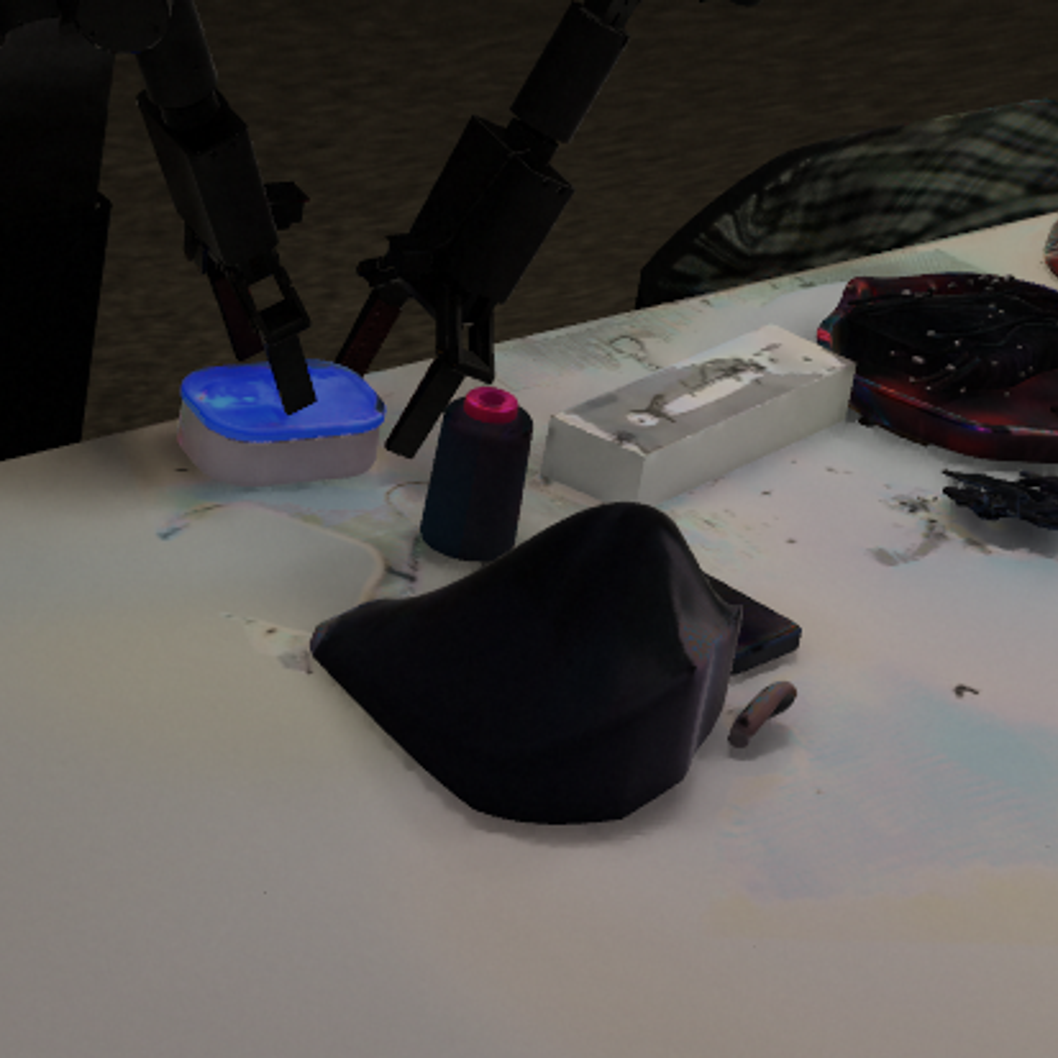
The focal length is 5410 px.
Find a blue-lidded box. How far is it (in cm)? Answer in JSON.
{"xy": [272, 467], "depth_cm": 363.2}
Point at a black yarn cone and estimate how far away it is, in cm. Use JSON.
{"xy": [464, 452], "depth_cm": 355.7}
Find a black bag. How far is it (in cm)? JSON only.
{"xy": [582, 636], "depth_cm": 336.4}
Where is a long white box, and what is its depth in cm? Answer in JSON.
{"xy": [644, 459], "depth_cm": 366.6}
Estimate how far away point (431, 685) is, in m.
3.37
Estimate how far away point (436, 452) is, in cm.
358.2
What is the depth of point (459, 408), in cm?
357.0
